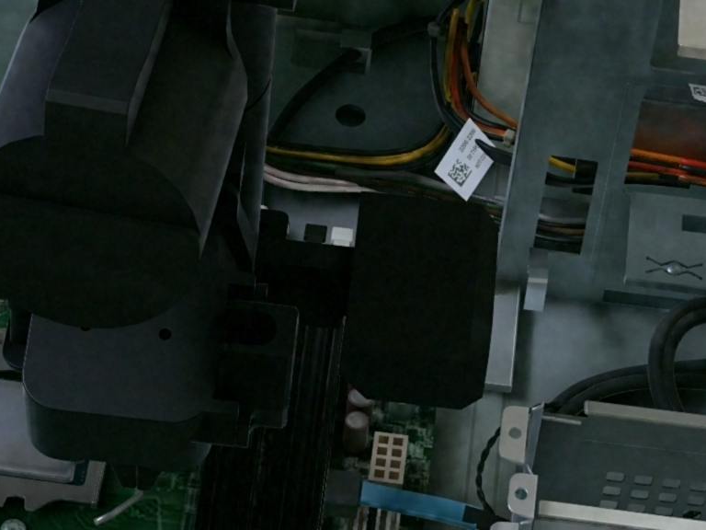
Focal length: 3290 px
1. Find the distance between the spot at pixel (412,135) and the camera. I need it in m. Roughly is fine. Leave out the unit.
1.08
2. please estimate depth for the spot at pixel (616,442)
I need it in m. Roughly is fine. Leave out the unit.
0.84
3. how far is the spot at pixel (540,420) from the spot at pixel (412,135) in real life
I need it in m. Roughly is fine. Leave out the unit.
0.26
